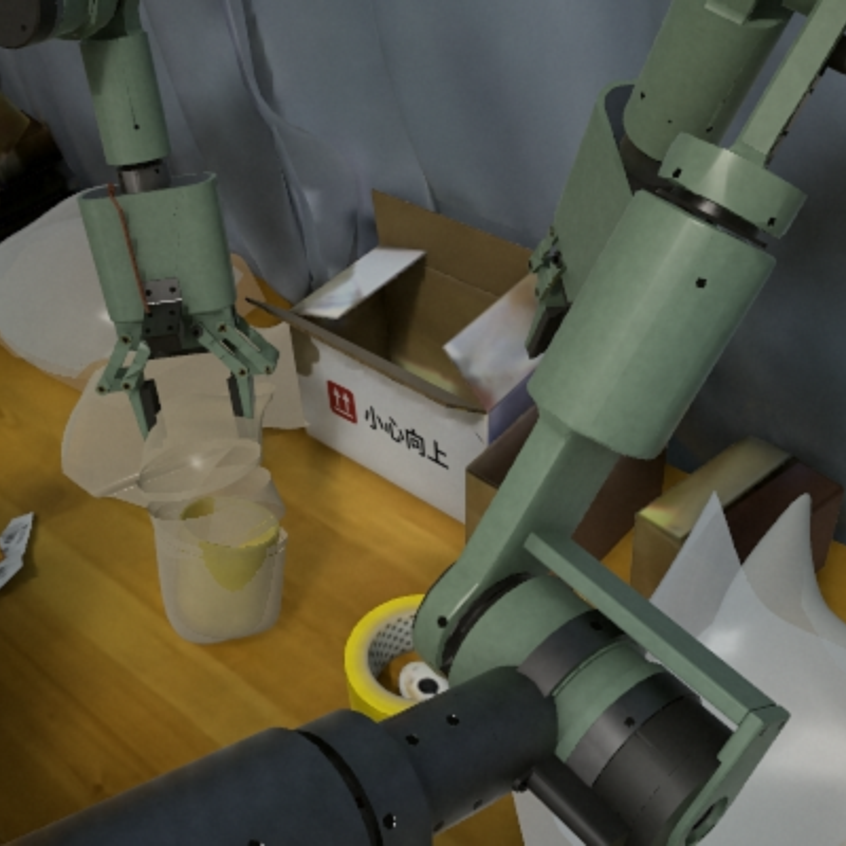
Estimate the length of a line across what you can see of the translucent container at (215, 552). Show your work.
Actual size ≈ 19.2 cm
Edge pixels: (201, 393), (223, 640)
Apparent size = sqrt((223 - 201)^2 + (640 - 393)^2) = 248 px
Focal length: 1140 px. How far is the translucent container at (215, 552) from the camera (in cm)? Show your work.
Distance = focal length * actual size / apparent size = 1140 * 19.2 / 248 = 88.3 cm
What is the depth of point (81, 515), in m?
1.052
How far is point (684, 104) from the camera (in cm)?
49.0
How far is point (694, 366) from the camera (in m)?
0.447
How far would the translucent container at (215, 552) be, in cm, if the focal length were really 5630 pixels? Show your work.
Distance = focal length * actual size / apparent size = 5630 * 19.2 / 248 = 435.9 cm
